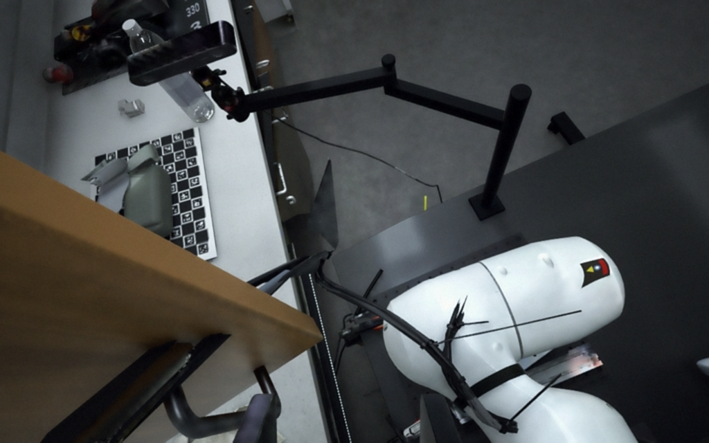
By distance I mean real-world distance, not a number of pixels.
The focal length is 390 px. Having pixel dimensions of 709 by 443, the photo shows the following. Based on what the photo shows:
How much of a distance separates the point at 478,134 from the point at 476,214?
3.691 feet

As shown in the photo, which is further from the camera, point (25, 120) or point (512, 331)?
point (25, 120)

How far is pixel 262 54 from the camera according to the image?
1715 mm

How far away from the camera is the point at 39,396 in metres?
0.134

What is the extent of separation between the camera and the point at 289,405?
0.746 meters

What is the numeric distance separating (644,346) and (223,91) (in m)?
0.866

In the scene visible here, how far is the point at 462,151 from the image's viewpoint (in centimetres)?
184.8

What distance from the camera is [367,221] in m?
1.802

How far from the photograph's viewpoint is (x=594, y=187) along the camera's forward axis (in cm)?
84.7

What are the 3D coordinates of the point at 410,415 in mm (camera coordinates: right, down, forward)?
(106, 370, 747)

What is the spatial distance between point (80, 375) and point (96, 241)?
0.074 meters

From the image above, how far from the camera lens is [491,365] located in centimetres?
35.5

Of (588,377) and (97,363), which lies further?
(588,377)

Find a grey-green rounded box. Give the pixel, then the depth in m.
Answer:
[131, 180], 0.900 m

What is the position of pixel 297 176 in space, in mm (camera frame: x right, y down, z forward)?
(-208, -165, 1428)

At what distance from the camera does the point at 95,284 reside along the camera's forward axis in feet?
0.339
